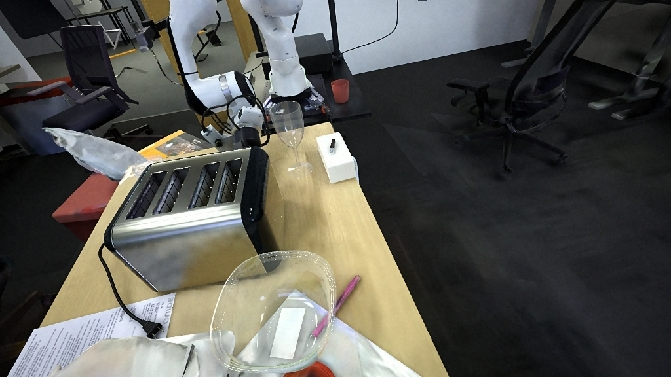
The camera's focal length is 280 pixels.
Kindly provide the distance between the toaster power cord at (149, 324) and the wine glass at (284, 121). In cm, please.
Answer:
51 cm.
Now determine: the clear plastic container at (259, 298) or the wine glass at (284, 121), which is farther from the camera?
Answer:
The wine glass.
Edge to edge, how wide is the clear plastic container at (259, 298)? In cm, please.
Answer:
19 cm.
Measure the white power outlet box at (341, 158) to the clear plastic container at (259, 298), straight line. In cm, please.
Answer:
42 cm.
